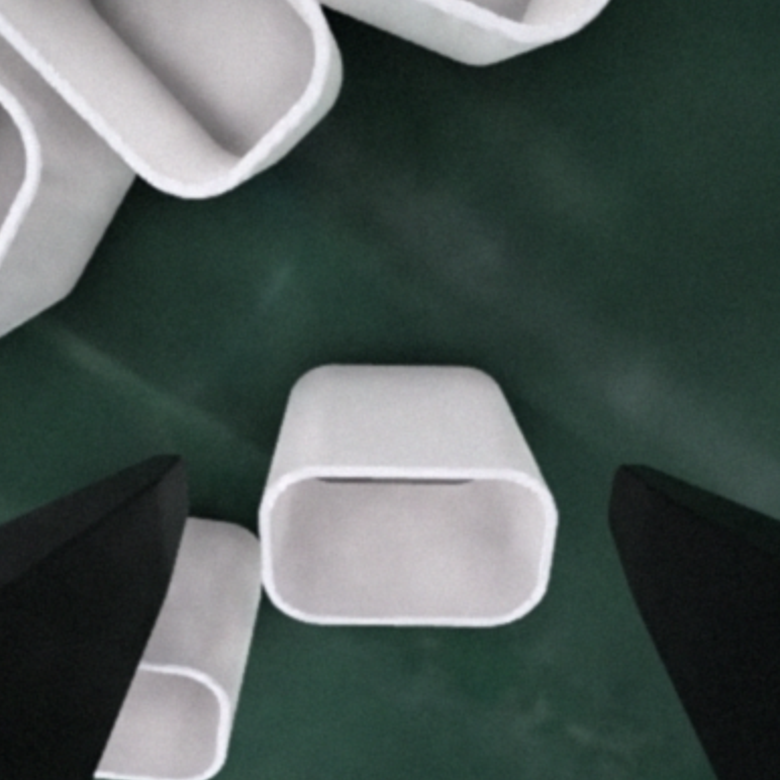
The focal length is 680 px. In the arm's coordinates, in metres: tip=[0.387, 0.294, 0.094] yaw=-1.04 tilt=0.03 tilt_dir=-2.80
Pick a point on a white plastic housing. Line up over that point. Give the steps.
White plastic housing: pixel (378, 494)
Where the gripper would land: (393, 419)
Offset right in the picture: about -0.003 m
Offset up in the picture: about -0.015 m
Picture right, in the arm's axes = (cos(yaw), sin(yaw)) = (cos(-1.04), sin(-1.04)) = (0.506, -0.862)
Picture up, in the arm's axes = (-sin(yaw), cos(yaw)) = (0.862, 0.506)
Move = offset right * picture right + offset up * picture up = -0.003 * (0.506, -0.862) + (-0.015) * (0.862, 0.506) = (-0.014, -0.005) m
Goal = tip + move = (0.387, 0.294) + (-0.014, -0.005) = (0.373, 0.289) m
Length of the move = sqrt((-0.014)^2 + (-0.005)^2) = 0.015 m
Lined up before moving (within 0.02 m)? 0.015 < 0.02, so yes
